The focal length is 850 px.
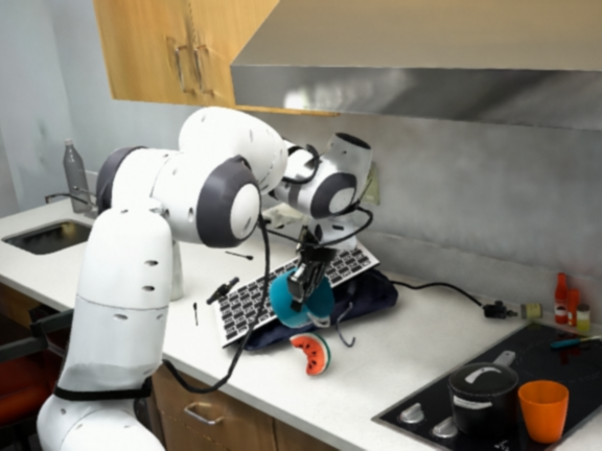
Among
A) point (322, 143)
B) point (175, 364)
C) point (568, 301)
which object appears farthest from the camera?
point (322, 143)

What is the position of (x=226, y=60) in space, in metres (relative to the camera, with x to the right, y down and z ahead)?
(-0.164, -0.364, 1.870)

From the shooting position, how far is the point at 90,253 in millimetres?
976

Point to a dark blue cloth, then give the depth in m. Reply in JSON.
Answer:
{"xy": [346, 304], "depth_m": 1.882}

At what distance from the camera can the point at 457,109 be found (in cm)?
112.2

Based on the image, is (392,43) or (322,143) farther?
(322,143)

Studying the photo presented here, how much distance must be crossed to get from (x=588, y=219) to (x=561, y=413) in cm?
50.6

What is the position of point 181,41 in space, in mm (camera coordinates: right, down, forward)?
(-279, -430, 1980)

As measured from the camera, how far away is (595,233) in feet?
5.602

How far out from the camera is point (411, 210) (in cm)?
207.7

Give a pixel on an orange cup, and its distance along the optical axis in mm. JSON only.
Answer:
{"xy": [554, 398], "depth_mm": 1397}

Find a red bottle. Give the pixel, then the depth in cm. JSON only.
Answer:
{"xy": [573, 295], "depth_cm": 173.7}

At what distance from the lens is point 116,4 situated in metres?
2.149

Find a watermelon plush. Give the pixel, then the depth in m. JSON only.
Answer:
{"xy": [318, 358], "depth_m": 1.695}

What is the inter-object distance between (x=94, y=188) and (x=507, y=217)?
1.932 meters

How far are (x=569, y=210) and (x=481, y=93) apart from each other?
0.738 m

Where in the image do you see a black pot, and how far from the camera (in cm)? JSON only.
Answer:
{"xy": [481, 410], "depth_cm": 138.2}

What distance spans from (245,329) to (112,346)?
0.883 metres

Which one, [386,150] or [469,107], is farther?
[386,150]

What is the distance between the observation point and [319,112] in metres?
1.689

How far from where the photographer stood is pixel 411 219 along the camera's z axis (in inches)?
82.15

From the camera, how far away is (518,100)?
104.6cm
